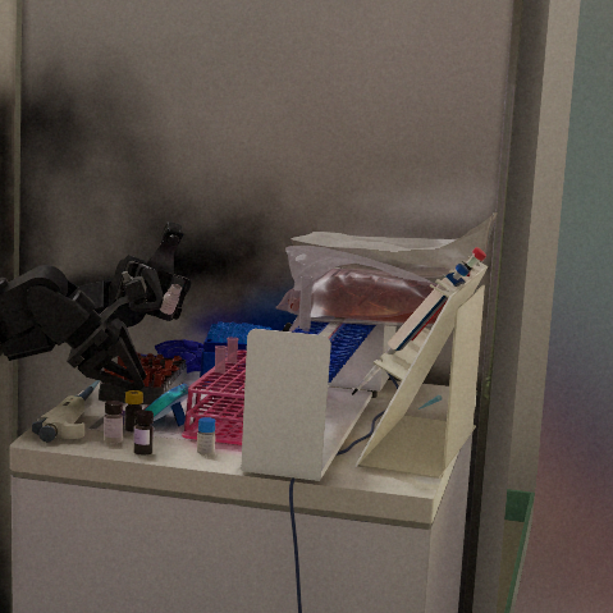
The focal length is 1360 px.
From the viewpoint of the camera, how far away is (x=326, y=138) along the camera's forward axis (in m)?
2.139

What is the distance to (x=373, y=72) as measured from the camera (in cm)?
210.5

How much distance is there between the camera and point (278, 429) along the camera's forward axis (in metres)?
1.613

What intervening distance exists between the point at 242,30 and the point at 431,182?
383mm

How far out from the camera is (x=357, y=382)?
6.566ft

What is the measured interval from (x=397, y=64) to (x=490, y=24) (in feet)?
0.501

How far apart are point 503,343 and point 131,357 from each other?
80.0 centimetres

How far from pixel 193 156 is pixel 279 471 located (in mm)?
737

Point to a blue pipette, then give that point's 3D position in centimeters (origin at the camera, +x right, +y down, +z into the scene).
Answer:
(433, 306), at (15.5, 0.0, 167.0)

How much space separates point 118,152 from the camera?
222.2 centimetres

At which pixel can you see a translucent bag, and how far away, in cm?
(435, 254), 183.3 cm

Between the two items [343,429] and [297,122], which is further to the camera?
[297,122]

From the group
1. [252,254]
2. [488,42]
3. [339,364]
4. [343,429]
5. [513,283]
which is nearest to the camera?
[339,364]

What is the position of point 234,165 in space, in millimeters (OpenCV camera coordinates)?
(-115, -226, 2181)

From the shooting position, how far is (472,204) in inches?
82.91

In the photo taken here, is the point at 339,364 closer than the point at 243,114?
Yes

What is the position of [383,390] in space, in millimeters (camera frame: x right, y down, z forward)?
(116, 128, 2060)

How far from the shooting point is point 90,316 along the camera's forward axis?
1.777m

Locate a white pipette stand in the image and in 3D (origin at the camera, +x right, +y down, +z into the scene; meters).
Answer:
[388,451], at (0.105, 0.186, 1.746)

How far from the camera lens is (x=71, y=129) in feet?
7.327
